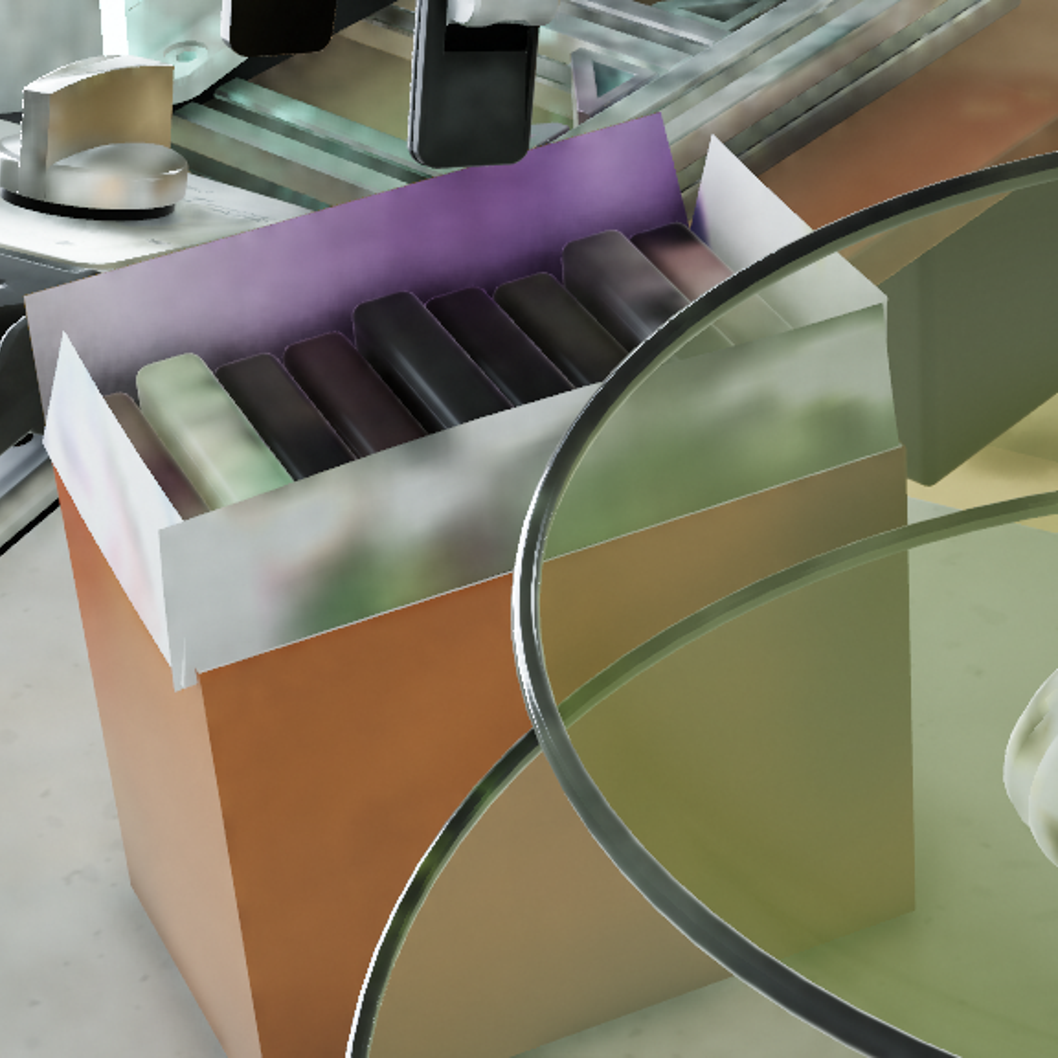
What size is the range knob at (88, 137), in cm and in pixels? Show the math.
True size ≈ 4.5 cm
Edge pixels: (5, 137), (170, 137)
Apparent size = 170 - 5 = 165 px
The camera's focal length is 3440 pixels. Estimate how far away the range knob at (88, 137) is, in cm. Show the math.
Distance = focal length × true size / apparent size = 3440 × 4.5 / 165 = 93.8 cm
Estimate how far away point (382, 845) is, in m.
0.610
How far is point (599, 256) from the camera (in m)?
0.652
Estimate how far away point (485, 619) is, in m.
0.593
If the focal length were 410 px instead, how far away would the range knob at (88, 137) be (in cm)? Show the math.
Distance = focal length × true size / apparent size = 410 × 4.5 / 165 = 11.2 cm
